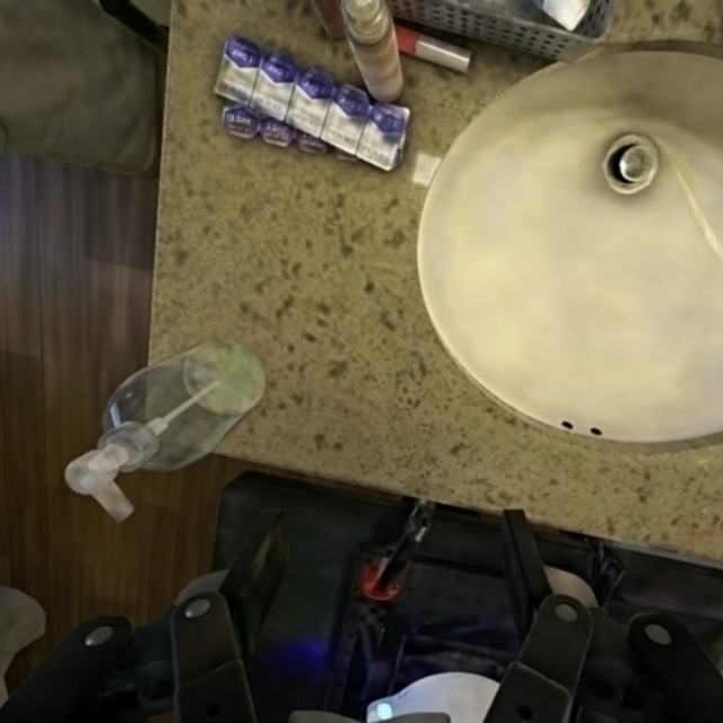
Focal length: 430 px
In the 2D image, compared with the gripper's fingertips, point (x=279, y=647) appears lower.
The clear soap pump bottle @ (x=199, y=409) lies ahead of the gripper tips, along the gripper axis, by 14 cm.
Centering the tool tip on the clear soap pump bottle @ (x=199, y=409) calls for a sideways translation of 15 cm left.
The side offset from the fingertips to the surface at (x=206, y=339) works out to 19 cm left.
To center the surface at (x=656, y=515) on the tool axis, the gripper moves 25 cm right and 18 cm down.
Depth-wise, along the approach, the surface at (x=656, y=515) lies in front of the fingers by 25 cm.
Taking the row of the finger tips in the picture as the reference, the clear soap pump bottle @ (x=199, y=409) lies above it.
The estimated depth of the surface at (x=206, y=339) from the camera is 39 cm.
